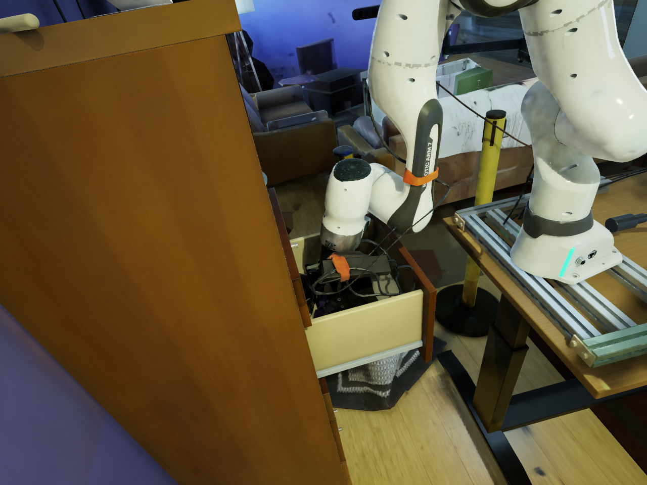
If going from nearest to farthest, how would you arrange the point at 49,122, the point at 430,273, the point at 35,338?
1. the point at 49,122
2. the point at 35,338
3. the point at 430,273

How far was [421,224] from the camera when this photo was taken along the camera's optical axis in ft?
2.23

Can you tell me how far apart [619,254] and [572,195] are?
251mm

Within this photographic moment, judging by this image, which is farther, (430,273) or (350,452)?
(430,273)

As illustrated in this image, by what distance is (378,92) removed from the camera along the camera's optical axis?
1.897 ft

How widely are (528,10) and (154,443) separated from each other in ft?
3.32

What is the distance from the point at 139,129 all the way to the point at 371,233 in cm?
67.4

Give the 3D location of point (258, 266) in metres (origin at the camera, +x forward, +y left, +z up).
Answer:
(0.545, 0.101, -0.037)

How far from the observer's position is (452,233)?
104.4 centimetres

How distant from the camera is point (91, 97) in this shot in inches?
14.64

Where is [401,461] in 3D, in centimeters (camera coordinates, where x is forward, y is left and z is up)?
(133.2, -29.2, -82.2)

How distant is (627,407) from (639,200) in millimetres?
873

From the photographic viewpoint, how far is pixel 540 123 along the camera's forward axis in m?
0.67

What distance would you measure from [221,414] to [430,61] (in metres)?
0.76

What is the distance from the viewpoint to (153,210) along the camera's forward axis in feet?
1.50

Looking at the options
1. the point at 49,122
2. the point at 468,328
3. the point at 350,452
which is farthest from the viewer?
the point at 468,328

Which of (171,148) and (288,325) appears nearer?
(171,148)

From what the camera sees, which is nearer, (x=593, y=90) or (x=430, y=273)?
(x=593, y=90)

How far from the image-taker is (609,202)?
3.367 feet

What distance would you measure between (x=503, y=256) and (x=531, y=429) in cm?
91.6

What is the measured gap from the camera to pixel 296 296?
0.61 metres

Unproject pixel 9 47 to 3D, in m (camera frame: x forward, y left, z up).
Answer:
(0.334, 0.296, 0.184)

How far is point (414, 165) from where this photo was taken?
60.8 centimetres
